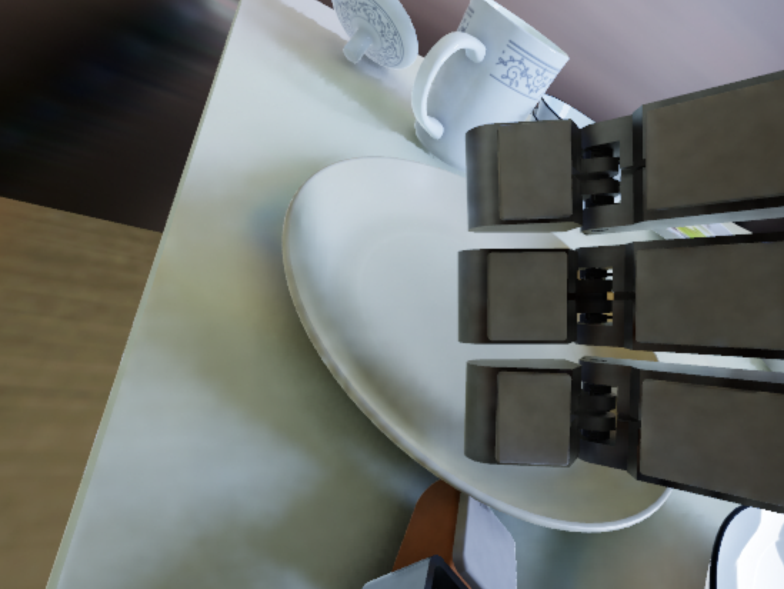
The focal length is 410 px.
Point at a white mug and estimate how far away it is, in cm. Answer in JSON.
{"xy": [483, 70], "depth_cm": 27.8}
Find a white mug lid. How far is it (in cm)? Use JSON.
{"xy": [392, 42], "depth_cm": 36.4}
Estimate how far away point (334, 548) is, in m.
0.109
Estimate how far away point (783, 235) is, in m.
0.098
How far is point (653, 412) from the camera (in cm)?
11.0
